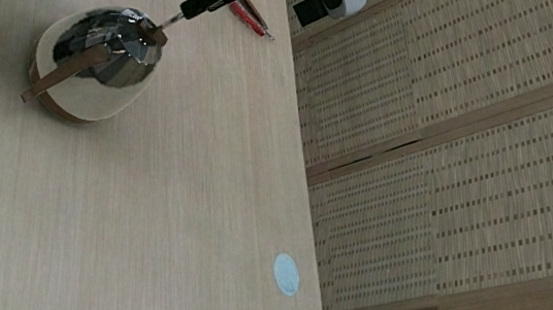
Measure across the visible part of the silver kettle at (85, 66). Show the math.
Physical span ~ 14.6 cm
Edge pixels: (58, 21), (113, 114)
Apparent span = sqrt((113 - 58)**2 + (114 - 21)**2) = 108 px
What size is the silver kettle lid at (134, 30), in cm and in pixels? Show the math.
Physical span ~ 7.7 cm
Edge pixels: (119, 15), (160, 56)
Apparent span = sqrt((160 - 119)**2 + (56 - 15)**2) = 58 px
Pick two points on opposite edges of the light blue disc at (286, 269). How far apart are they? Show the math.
Physical span ~ 7.4 cm
Edge pixels: (286, 254), (286, 295)
Apparent span = 295 - 254 = 41 px
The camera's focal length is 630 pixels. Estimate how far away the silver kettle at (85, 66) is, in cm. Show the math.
Distance from the camera = focal length * physical span / apparent span = 630 * 14.6 / 108 = 85.2 cm
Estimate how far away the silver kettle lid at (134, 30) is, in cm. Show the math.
Distance from the camera = focal length * physical span / apparent span = 630 * 7.7 / 58 = 83.6 cm
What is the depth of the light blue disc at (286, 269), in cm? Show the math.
Distance from the camera = focal length * physical span / apparent span = 630 * 7.4 / 41 = 113.7 cm
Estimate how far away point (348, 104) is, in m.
1.945
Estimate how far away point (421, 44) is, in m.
1.849
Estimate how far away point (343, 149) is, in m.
1.889
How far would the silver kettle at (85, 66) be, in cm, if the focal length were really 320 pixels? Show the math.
Distance from the camera = focal length * physical span / apparent span = 320 * 14.6 / 108 = 43.3 cm
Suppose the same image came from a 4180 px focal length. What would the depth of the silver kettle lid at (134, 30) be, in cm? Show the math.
Distance from the camera = focal length * physical span / apparent span = 4180 * 7.7 / 58 = 554.9 cm
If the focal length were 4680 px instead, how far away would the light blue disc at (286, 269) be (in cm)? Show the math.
Distance from the camera = focal length * physical span / apparent span = 4680 * 7.4 / 41 = 844.7 cm
